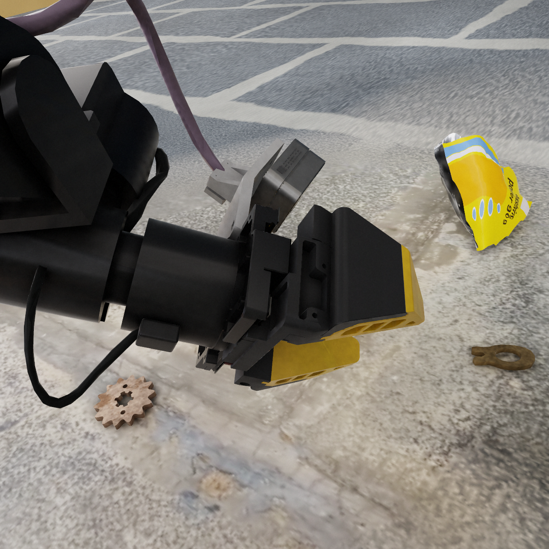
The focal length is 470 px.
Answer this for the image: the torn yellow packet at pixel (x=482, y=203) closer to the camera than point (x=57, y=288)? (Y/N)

N.

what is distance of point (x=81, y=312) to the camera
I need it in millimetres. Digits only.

211

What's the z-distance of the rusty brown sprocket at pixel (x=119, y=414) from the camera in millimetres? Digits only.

436

